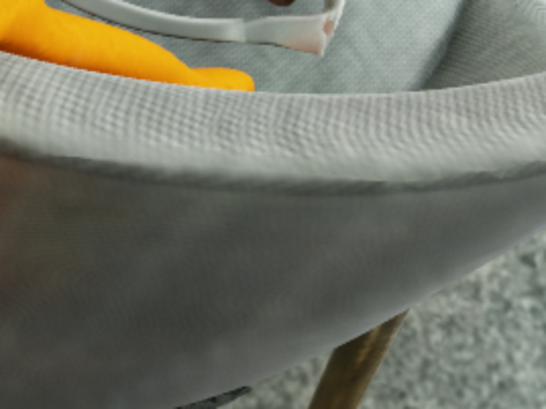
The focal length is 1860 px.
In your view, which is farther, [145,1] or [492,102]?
[145,1]

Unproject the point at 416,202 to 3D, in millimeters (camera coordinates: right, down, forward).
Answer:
(36, -1, 467)

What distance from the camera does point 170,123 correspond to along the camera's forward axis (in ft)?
1.42

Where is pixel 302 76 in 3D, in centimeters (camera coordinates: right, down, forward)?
(1.4, -5.9, 85.1)

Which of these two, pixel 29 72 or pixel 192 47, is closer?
pixel 29 72

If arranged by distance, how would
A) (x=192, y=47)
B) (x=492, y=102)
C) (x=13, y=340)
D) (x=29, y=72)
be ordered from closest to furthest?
(x=29, y=72) < (x=492, y=102) < (x=13, y=340) < (x=192, y=47)

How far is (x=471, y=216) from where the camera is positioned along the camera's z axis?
0.51 m

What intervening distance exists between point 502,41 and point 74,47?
1.363 ft

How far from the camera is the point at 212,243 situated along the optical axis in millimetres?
496

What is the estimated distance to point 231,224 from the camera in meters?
0.47

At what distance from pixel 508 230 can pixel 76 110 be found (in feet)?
0.57

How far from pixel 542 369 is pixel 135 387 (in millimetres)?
695

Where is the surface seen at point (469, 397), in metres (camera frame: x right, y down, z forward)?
(0.140, 0.138, 1.338)

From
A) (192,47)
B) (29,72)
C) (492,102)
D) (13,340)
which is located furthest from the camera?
(192,47)

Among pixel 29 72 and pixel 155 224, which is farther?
pixel 155 224

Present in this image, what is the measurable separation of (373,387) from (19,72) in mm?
915

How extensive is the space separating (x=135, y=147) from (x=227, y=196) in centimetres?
2.9

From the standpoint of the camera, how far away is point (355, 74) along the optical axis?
0.86 m

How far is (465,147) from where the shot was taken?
1.478 feet

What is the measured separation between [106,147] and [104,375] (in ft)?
0.87

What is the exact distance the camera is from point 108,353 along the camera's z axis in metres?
0.64

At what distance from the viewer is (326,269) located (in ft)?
1.77

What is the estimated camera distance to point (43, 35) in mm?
457
